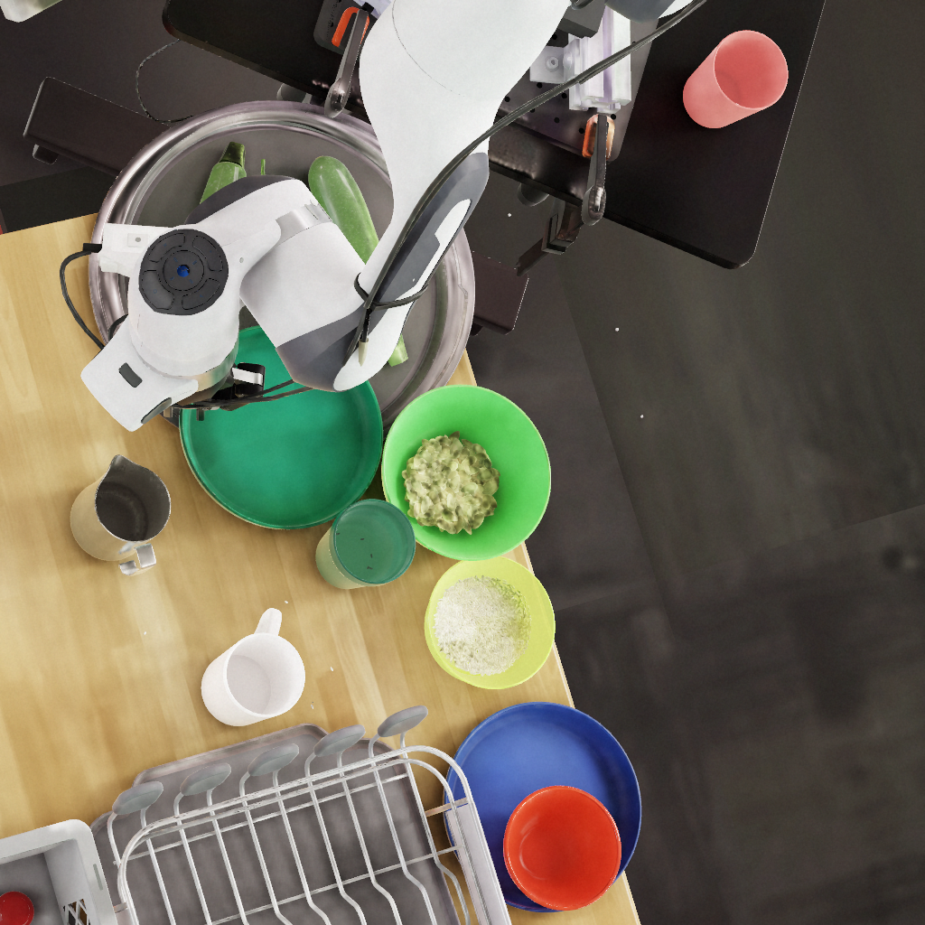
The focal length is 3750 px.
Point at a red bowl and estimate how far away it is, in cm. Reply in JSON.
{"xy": [552, 870], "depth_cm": 330.6}
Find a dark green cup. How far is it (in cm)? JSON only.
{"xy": [375, 557], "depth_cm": 330.8}
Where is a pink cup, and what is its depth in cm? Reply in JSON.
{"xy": [756, 80], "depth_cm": 349.7}
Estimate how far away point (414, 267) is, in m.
2.884
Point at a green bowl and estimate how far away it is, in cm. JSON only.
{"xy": [422, 418], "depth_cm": 332.6}
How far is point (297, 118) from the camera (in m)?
3.365
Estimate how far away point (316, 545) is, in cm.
329.8
